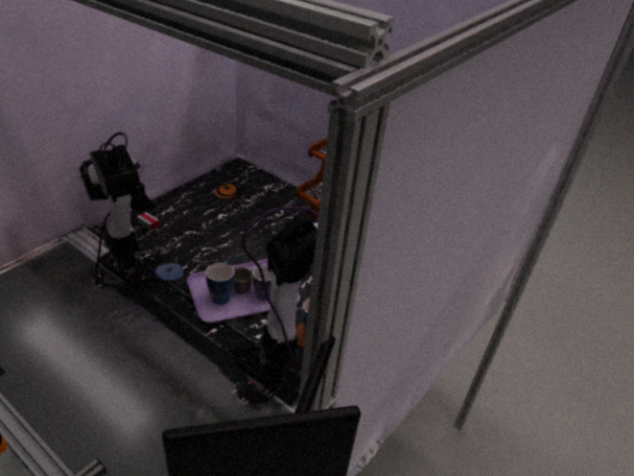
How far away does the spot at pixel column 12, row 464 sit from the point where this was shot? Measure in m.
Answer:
1.92 m
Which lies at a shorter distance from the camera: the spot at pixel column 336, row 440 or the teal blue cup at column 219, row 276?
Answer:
the spot at pixel column 336, row 440
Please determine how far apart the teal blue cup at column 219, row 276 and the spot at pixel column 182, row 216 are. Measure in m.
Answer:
0.42 m
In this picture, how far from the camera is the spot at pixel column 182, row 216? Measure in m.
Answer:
1.97 m
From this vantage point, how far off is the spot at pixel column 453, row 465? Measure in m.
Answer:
2.13 m
